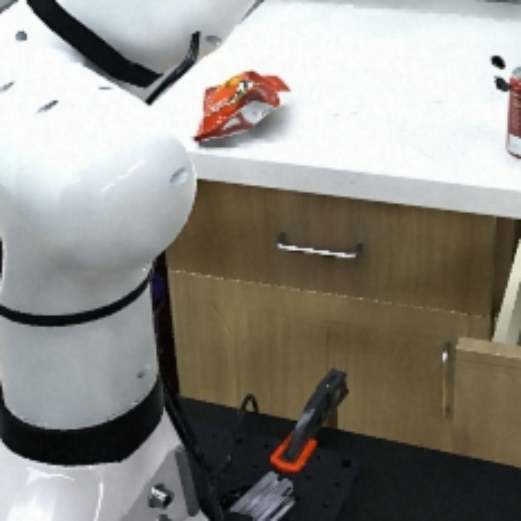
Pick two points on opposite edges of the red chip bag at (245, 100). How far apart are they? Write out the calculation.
True span ≈ 11.9 cm
Opposite edges: (199, 121), (285, 83)
Span in pixels = √((285 - 199)² + (121 - 83)²) = 94 px
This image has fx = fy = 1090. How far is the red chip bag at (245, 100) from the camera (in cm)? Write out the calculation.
Distance from the camera = focal length · true span / span in pixels = 1090 · 11.9 / 94 = 138.0 cm
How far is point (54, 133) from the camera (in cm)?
62.8
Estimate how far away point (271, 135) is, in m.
1.35
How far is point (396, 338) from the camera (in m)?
1.39
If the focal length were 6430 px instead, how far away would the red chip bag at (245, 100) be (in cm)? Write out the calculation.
Distance from the camera = focal length · true span / span in pixels = 6430 · 11.9 / 94 = 814.0 cm
